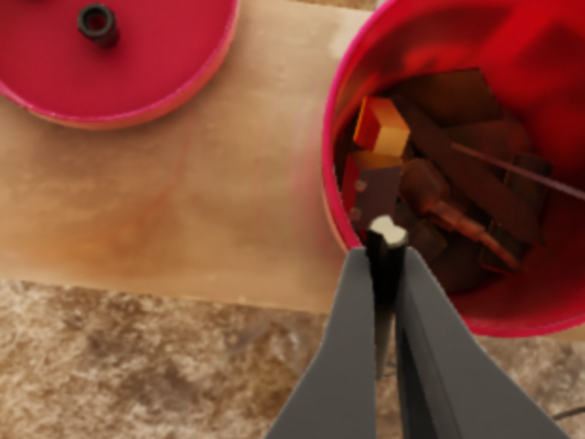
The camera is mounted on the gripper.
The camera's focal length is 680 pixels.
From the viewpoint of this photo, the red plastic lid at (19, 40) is 29.5cm away.
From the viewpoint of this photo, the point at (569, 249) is 25.8cm away.
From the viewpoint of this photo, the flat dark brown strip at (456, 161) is 27.9cm away.
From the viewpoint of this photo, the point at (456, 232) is 29.2cm away.
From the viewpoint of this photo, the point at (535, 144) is 29.6cm away.
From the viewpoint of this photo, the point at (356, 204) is 24.6cm away.
